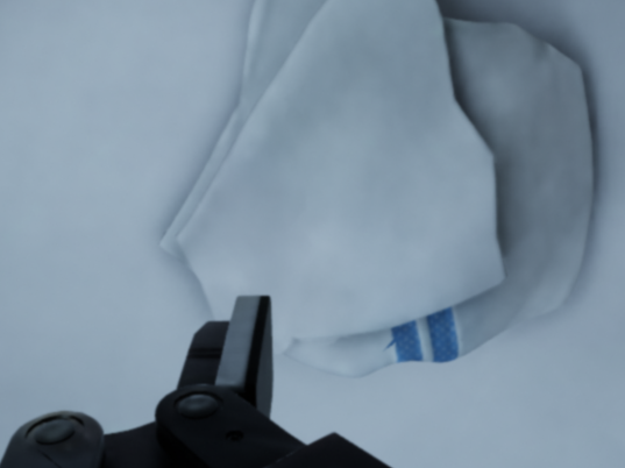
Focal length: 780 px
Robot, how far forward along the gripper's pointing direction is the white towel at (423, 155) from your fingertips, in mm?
The forward distance from the fingertips along the gripper's axis to the white towel is 97 mm.

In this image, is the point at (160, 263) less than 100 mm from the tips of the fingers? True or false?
false

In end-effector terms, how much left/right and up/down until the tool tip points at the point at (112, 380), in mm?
You point straight at the point at (112, 380) after moving 123 mm left and 110 mm down.

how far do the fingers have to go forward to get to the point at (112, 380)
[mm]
To be level with the point at (112, 380), the gripper must still advance 162 mm.

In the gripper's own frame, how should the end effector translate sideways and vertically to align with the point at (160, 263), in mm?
To line the gripper up with the point at (160, 263) in its own frame, it should move 98 mm left and 53 mm down.

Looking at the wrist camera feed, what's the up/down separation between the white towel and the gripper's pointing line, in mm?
Measured in the wrist cam image, the white towel's vertical distance from the end effector's aim line is 11 mm up.

